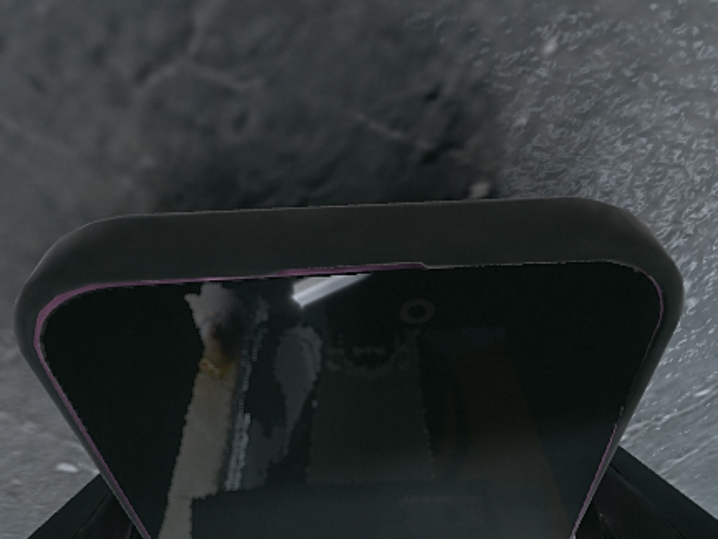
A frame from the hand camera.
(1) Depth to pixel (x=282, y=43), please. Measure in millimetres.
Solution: 66
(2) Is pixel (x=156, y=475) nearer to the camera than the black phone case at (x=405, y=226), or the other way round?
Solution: black phone case at (x=405, y=226)
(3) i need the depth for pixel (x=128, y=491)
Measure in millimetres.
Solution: 80
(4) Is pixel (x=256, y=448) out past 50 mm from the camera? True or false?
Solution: true
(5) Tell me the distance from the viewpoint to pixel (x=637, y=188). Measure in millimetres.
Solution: 83
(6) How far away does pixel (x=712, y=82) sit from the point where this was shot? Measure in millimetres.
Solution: 73
